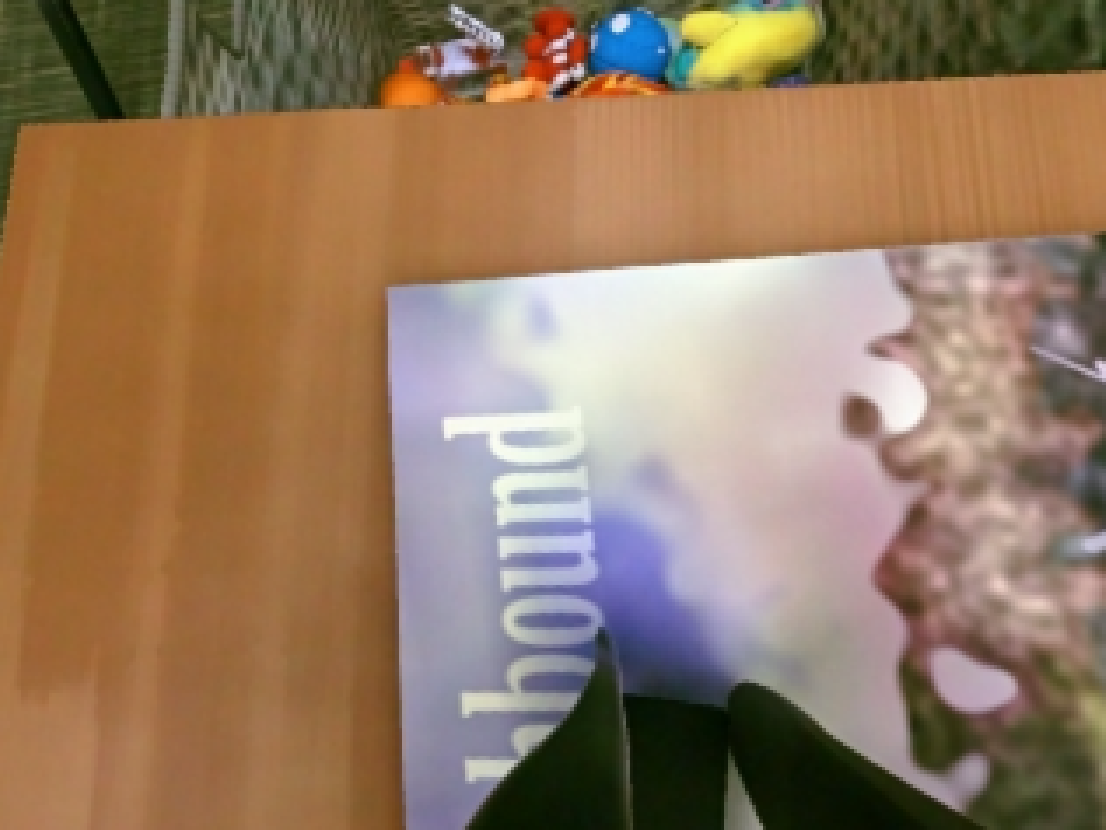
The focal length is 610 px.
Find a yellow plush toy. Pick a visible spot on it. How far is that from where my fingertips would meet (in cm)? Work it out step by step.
Where the fingertips would meet: pixel (666, 676), depth ~ 14.6 cm
Yellow plush toy: pixel (789, 19), depth ~ 58.5 cm
Forward = object depth - fingertip depth = 58.5 - 14.6 = 43.9 cm
Right of the fingertips ~ 23.6 cm
Down from the fingertips ~ -44.0 cm
Distance = sqrt(forward**2 + right**2 + down**2) = sqrt(43.9**2 + 23.6**2 + (-44.0)**2) = 66.5 cm
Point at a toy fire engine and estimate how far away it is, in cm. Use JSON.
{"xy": [449, 68], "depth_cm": 64.5}
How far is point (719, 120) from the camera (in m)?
0.174
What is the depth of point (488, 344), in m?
0.167
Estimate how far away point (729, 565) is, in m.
0.151
